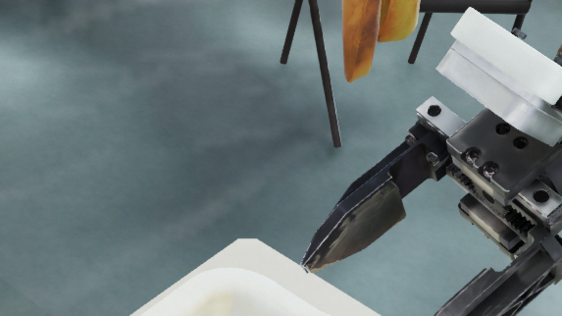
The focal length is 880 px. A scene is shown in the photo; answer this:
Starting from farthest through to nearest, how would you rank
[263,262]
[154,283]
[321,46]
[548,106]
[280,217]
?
1. [321,46]
2. [280,217]
3. [154,283]
4. [263,262]
5. [548,106]

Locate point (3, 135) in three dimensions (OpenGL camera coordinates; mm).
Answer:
(-643, 51, -2036)

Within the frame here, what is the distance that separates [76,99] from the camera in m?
2.22

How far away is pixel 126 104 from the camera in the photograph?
2244 mm

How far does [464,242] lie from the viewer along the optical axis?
2035 millimetres

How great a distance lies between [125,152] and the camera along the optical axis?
207.3 centimetres

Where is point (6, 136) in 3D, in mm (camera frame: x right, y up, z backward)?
(-636, 49, -2035)

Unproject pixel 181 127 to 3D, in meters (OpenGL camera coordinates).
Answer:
(-0.248, 0.077, -2.208)

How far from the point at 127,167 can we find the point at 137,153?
0.06 metres

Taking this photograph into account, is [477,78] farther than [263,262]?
No

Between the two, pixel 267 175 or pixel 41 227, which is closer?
pixel 41 227

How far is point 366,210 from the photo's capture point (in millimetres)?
366

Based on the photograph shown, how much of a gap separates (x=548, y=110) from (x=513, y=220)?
78 millimetres

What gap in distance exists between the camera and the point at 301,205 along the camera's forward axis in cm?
203.4

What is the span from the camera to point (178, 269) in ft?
5.84

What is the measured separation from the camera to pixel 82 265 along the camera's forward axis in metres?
1.74

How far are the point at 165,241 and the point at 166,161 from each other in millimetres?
290

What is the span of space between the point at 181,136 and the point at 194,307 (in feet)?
5.68

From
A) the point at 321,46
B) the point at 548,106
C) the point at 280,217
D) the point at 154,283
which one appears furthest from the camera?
the point at 321,46

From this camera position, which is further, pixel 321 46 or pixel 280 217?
pixel 321 46

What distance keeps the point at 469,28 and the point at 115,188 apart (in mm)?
1703

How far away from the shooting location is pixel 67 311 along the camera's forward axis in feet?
5.34

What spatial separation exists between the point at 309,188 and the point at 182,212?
32.9 cm
